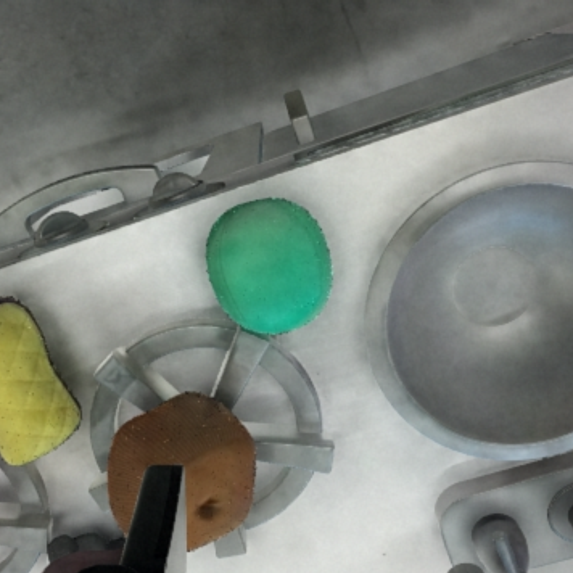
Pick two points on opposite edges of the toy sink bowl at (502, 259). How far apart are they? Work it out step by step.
Real size: about 16.2 cm
Edge pixels: (501, 164), (501, 459)
Size in the image = 459 - 164 = 295 px
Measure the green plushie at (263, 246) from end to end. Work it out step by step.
Real size: about 6.7 cm
Edge pixels: (248, 201), (292, 331)
Size in the image = sqrt((292 - 248)^2 + (331 - 201)^2) = 137 px
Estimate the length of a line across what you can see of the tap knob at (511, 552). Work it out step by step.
Real size: about 2.6 cm
Edge pixels: (484, 566), (527, 544)
Size in the image = sqrt((527 - 484)^2 + (566 - 544)^2) = 48 px
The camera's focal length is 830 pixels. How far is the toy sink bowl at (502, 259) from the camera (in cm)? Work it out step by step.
Depth = focal length * real size / size in the image = 830 * 16.2 / 295 = 45.6 cm
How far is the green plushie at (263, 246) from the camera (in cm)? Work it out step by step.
Depth = focal length * real size / size in the image = 830 * 6.7 / 137 = 40.6 cm
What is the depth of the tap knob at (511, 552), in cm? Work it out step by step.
Depth = focal length * real size / size in the image = 830 * 2.6 / 48 = 45.0 cm
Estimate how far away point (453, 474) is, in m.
0.480
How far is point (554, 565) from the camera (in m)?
0.496
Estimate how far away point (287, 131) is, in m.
0.649
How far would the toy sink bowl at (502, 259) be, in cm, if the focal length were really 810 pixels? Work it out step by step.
Depth = focal length * real size / size in the image = 810 * 16.2 / 295 = 44.5 cm
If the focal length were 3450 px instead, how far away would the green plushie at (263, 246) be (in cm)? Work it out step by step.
Depth = focal length * real size / size in the image = 3450 * 6.7 / 137 = 168.7 cm
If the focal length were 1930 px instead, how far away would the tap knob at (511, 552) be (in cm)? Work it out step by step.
Depth = focal length * real size / size in the image = 1930 * 2.6 / 48 = 104.5 cm
